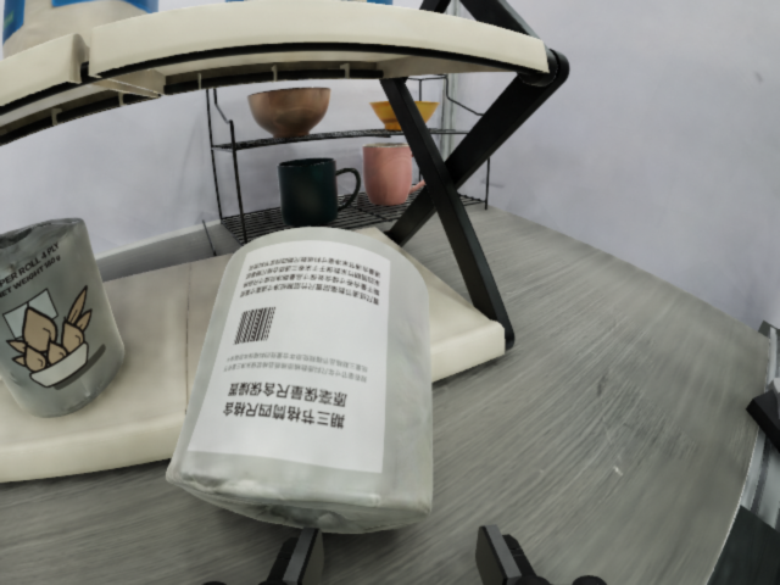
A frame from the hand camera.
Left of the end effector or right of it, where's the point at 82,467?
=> left
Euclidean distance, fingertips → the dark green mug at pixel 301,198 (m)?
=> roughly 0.436 m
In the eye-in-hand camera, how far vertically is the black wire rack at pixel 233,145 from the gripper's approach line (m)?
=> 0.276 m up
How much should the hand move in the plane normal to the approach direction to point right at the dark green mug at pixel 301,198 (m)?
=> 0.124 m to the left / 0.242 m up
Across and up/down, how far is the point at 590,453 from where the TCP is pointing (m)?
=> 0.126 m to the right / 0.002 m up
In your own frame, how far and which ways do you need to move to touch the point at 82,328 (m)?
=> 0.202 m to the left / 0.084 m up / 0.047 m forward
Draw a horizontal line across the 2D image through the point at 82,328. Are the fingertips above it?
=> no
